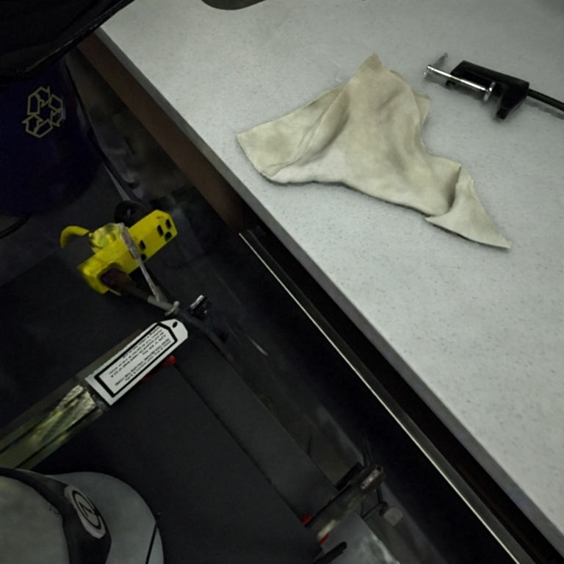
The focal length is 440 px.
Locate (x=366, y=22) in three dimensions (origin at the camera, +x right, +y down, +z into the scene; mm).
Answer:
(122, -374, 638)

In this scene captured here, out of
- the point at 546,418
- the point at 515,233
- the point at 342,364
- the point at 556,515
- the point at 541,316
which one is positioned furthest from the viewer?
the point at 342,364

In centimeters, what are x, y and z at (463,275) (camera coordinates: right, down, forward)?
(17.8, -0.6, 43.4)

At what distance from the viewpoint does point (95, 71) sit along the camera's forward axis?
120.5 centimetres

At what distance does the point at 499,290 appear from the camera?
1.403ft

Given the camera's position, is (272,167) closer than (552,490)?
No

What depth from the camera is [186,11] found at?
24.97 inches

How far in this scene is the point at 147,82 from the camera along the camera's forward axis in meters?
0.569

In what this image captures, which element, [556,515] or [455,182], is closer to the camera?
[556,515]

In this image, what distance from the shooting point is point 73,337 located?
1.483 ft

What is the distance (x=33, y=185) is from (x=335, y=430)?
3.875 ft

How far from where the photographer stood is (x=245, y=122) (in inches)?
20.78

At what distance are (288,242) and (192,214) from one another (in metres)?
0.822

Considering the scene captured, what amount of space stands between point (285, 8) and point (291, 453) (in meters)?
0.607

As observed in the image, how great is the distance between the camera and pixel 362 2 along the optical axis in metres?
0.663

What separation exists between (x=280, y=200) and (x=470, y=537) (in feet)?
3.434

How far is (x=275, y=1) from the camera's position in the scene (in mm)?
656
